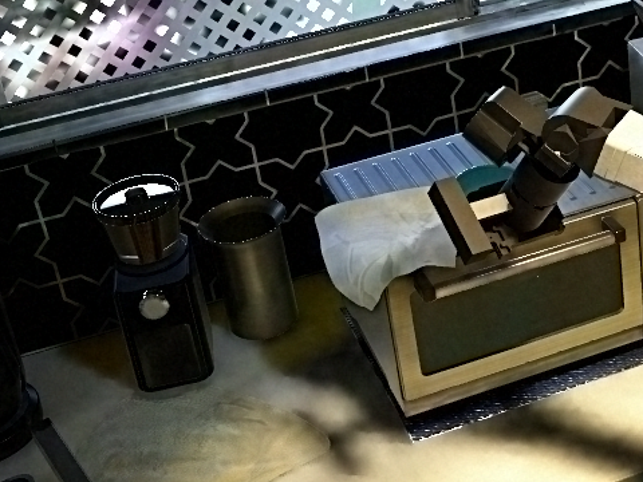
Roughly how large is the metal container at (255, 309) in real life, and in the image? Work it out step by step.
Actual span ~ 21.3 cm
Opposite edges: (235, 199), (278, 334)
Apparent span = sqrt((278 - 235)**2 + (334 - 199)**2) = 142 px
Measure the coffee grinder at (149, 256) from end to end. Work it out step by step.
Actual span ~ 30.8 cm
Opposite edges: (131, 176), (179, 386)
Apparent span = sqrt((179 - 131)**2 + (386 - 176)**2) = 215 px
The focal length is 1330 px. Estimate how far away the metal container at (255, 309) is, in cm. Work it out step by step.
Depth = focal length * actual span / apparent span = 1330 * 21.3 / 142 = 199.5 cm
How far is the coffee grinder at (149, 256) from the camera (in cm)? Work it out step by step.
Depth = focal length * actual span / apparent span = 1330 * 30.8 / 215 = 190.5 cm
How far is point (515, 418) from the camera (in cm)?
176.4
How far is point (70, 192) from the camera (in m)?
1.953
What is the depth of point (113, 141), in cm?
194.2
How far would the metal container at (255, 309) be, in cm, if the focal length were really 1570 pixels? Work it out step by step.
Depth = focal length * actual span / apparent span = 1570 * 21.3 / 142 = 235.5 cm
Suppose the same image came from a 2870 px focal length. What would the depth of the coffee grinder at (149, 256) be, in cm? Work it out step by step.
Depth = focal length * actual span / apparent span = 2870 * 30.8 / 215 = 411.1 cm
